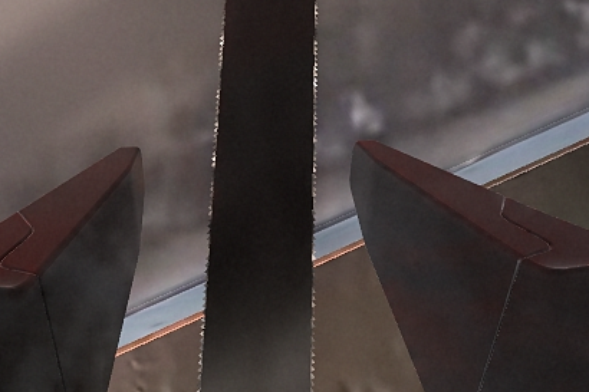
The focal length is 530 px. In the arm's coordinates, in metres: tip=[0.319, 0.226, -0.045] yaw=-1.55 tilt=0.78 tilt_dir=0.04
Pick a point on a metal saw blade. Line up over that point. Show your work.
Metal saw blade: pixel (257, 191)
Where the gripper would land: (245, 180)
Offset right in the picture ~ 0.003 m
Offset up in the picture ~ -0.003 m
Picture right, in the arm's axes = (cos(yaw), sin(yaw)) = (cos(-1.55), sin(-1.55)) = (0.021, -1.000)
Picture up, in the arm's axes = (-sin(yaw), cos(yaw)) = (1.000, 0.021)
Move = offset right * picture right + offset up * picture up = 0.003 * (0.021, -1.000) + (-0.003) * (1.000, 0.021) = (-0.003, -0.003) m
Target = tip + move = (0.319, 0.226) + (-0.003, -0.003) = (0.316, 0.223) m
Distance to move = sqrt((-0.003)**2 + (-0.003)**2) = 0.004 m
Lined up before moving (within 0.02 m)? 0.004 < 0.02, so yes
